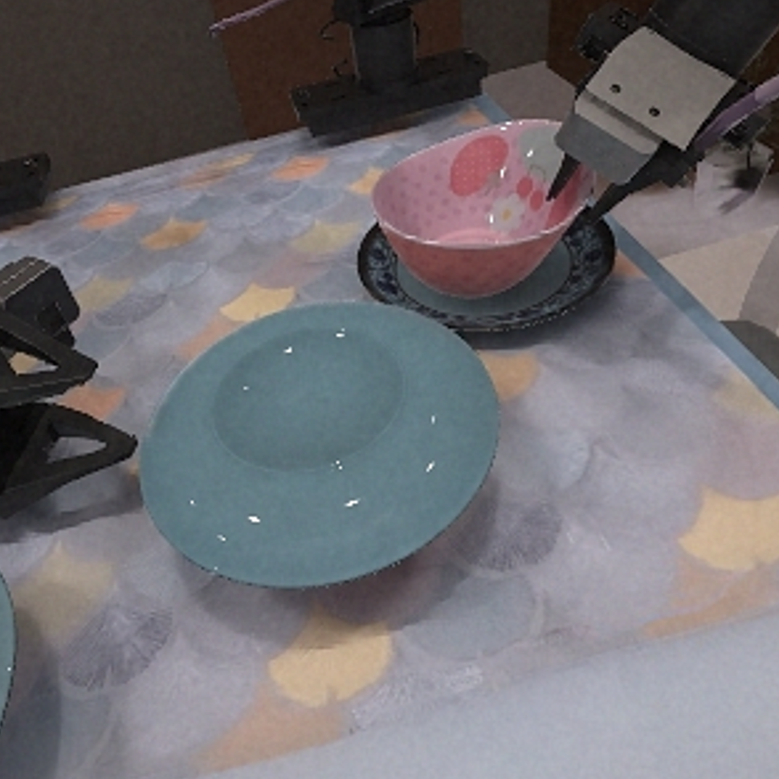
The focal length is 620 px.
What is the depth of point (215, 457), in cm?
28.1
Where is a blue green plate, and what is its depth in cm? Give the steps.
Pixel: (290, 430)
Edge pixels: (143, 503), (492, 386)
Apparent size = sqrt((492 - 143)^2 + (503 - 386)^2) = 368 px
Actual size: about 17.2 cm
Distance = focal length * actual size / apparent size = 620 * 17.2 / 368 = 29.0 cm
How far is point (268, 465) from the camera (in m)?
0.27
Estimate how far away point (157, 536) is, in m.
0.34
